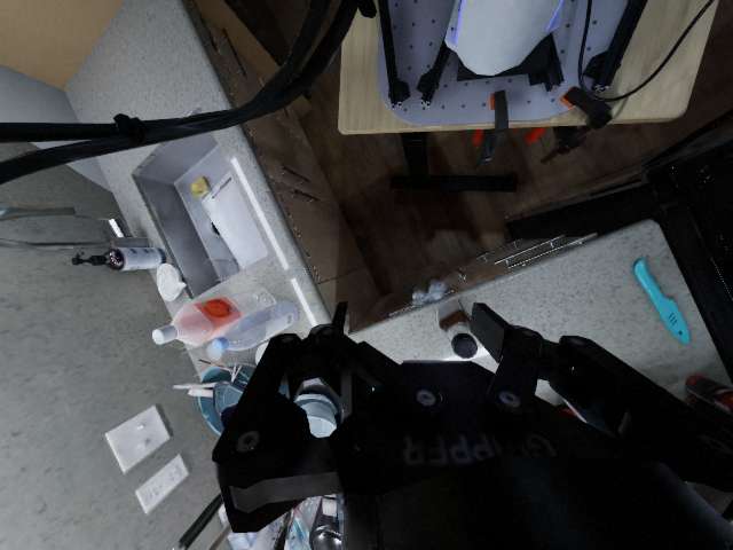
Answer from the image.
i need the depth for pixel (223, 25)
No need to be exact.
Approx. 90 centimetres
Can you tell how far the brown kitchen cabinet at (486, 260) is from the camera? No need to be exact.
Approx. 100 centimetres
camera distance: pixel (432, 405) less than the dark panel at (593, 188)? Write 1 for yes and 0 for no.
1
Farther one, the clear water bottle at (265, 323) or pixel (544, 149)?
Pixel (544, 149)
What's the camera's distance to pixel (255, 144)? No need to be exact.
Approx. 80 centimetres
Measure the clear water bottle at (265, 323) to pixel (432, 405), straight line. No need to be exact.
Approx. 58 centimetres
